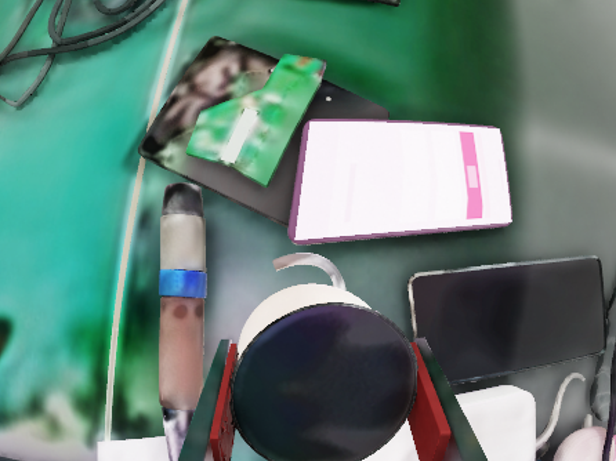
Are the gripper and the green circuit board seen at (239, 126) aligned to within 3 centimetres? (Y/N) Answer: N
State the distance between the gripper fingertips and the black phone seen at (546, 302). (in centimetres) Roughly is fine. Don't use digits. Answer: twenty-two centimetres
what's the forward distance to the pink phone seen at (432, 163) from the fingertips along the gripper's axis
(in centimetres) Roughly is fine. Don't use digits. Answer: sixteen centimetres
Side offset from my fingertips to the pink phone seen at (432, 163) (centimetres)? Roughly is fine. Don't use digits. Answer: right by eight centimetres
